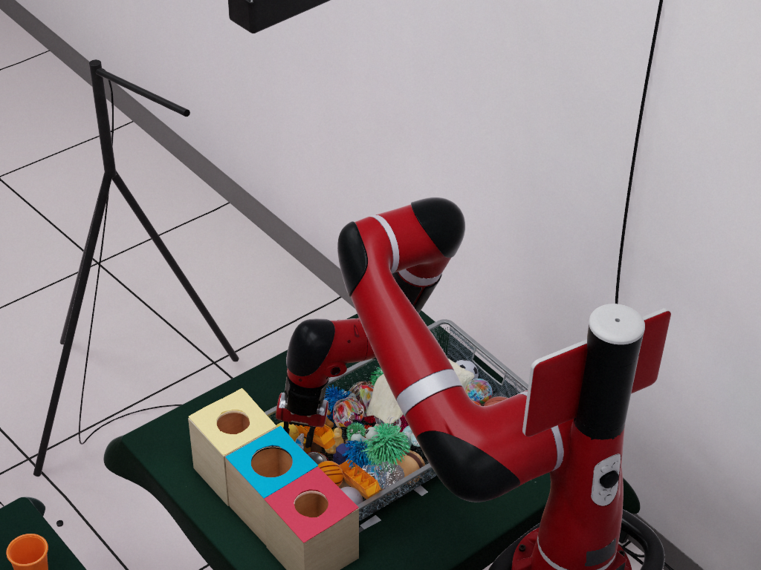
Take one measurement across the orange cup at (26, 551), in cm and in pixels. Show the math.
Physical size: about 7.5 cm
Edges: (6, 551), (47, 551)
Apparent size = 47 - 6 = 41 px
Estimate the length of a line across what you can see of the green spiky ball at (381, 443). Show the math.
Physical size: about 9.1 cm
Edges: (365, 442), (410, 447)
Apparent size = sqrt((410 - 365)^2 + (447 - 442)^2) = 45 px
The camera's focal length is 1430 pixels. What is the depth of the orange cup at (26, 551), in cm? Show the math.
Distance from the camera = focal length * physical size / apparent size = 1430 * 7.5 / 41 = 261.6 cm
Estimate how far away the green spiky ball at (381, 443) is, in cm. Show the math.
Distance from the camera = focal length * physical size / apparent size = 1430 * 9.1 / 45 = 289.2 cm
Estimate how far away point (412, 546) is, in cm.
279.0
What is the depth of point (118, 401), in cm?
410.3
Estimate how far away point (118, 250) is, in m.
4.617
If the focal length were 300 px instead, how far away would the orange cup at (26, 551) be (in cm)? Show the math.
Distance from the camera = focal length * physical size / apparent size = 300 * 7.5 / 41 = 54.9 cm
